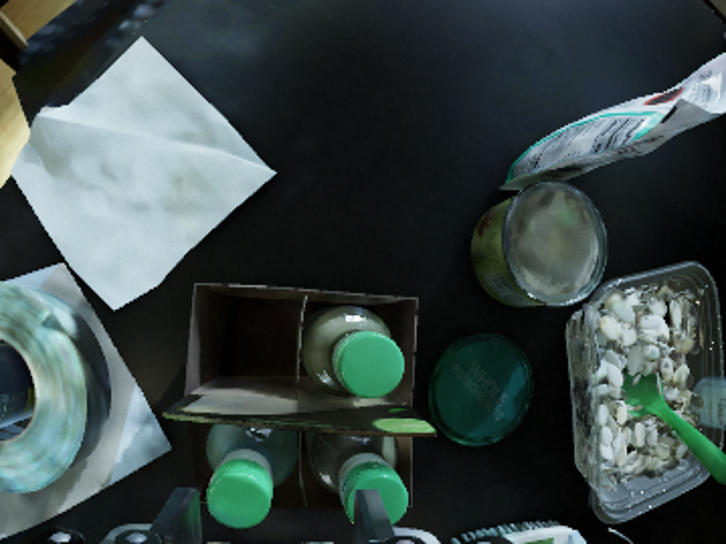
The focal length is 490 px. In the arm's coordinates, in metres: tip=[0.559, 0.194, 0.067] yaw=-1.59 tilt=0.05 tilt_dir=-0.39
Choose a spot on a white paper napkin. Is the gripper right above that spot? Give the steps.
White paper napkin: at (138, 187)
Going straight down, the gripper lands at: (280, 451)
Offset right in the picture ≈ -0.109 m
Offset up in the picture ≈ 0.159 m
Picture right, in the arm's axes = (cos(yaw), sin(yaw)) = (cos(-1.59), sin(-1.59)) = (-0.019, -1.000)
Picture up, in the arm's axes = (-sin(yaw), cos(yaw)) = (1.000, -0.019)
Move = offset right · picture right + offset up · picture up = -0.109 · (-0.019, -1.000) + 0.159 · (1.000, -0.019) = (0.161, 0.106) m
Goal = tip + move = (0.559, 0.194) + (0.161, 0.106) = (0.720, 0.300) m
Length of the move = √(0.161² + 0.106²) = 0.193 m
Lined up (within 0.02 m)? 0.193 ≥ 0.02, so no
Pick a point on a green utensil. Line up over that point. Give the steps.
Green utensil: at (638, 395)
Going straight down, the gripper lands at: (280, 451)
Offset right in the picture ≈ 0.278 m
Offset up in the picture ≈ -0.007 m (as if seen from straight overhead; perspective puts the point's pixel above the landing spot)
Picture right, in the arm's axes = (cos(yaw), sin(yaw)) = (cos(-1.59), sin(-1.59)) = (-0.019, -1.000)
Picture up, in the arm's axes = (-sin(yaw), cos(yaw)) = (1.000, -0.019)
Move = offset right · picture right + offset up · picture up = 0.278 · (-0.019, -1.000) + (-0.007) · (1.000, -0.019) = (-0.012, -0.278) m
Goal = tip + move = (0.559, 0.194) + (-0.012, -0.278) = (0.547, -0.084) m
Length of the move = √((-0.012)² + (-0.278)²) = 0.278 m
Lined up before the move (within 0.02 m)? 0.278 ≥ 0.02, so no
